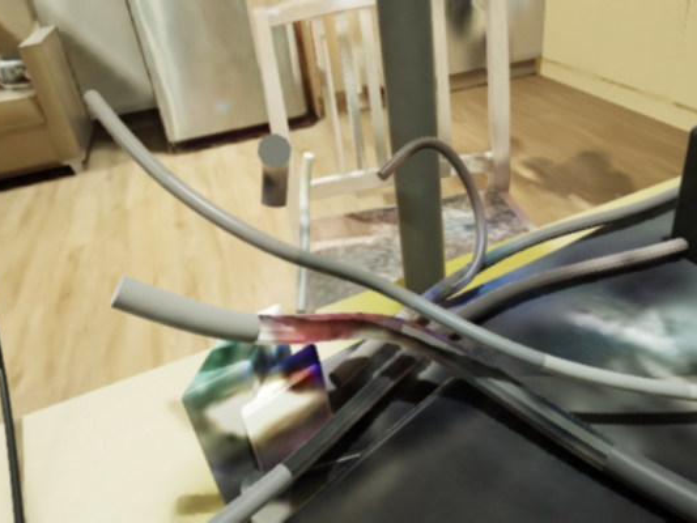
the depth at the chair at pixel <259, 13> in cm? Leave out the unit. 102.2
What distance is the point at <595, 341> from the camera at in cm? Leave out the unit. 23.0
Tell me how far into the scene the point at <370, 442> sits, measured from the camera. (Unit: cm) Leave out the unit. 19.9
Estimate how far from the lens the point at <226, 305> is. (Unit: cm) Leave out the unit. 174.0
How far apart are the point at <595, 341> and the chair at pixel <259, 13> in real space, point to point in cm? Leave out the unit. 95.9
Is the point at <253, 387> less than 10 centimetres away from where the picture was taken? True or false? False.
Estimate how far the point at <344, 254> lies from the point at <226, 305> in the physical scene. (Unit: cm) Leave out the unit. 79.7
